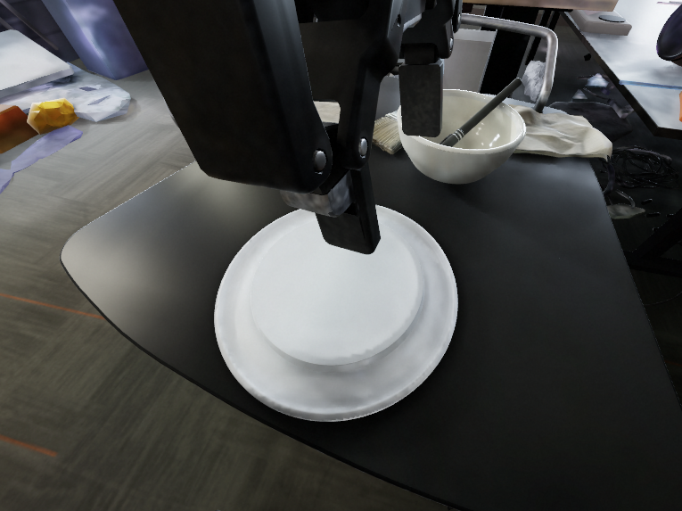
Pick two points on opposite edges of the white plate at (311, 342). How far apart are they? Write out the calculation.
Physical size ≈ 18.4 cm
Opposite edges: (214, 320), (457, 308)
Size in pixels = √((457 − 214)² + (320 − 308)²) = 243 px
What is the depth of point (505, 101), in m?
0.477
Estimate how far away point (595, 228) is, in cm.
29.3
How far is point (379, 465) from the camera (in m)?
0.167
